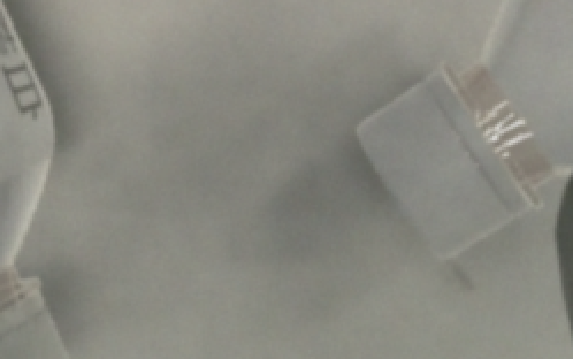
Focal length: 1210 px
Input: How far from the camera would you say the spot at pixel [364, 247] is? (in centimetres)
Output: The depth is 26.3 cm.
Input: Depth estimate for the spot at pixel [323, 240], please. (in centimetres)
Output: It's roughly 26.4 cm from the lens.
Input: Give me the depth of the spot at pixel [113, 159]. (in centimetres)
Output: About 26.4 cm from the camera.
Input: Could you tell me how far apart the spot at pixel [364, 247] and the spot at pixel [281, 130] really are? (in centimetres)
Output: Somewhere around 3.1 cm.
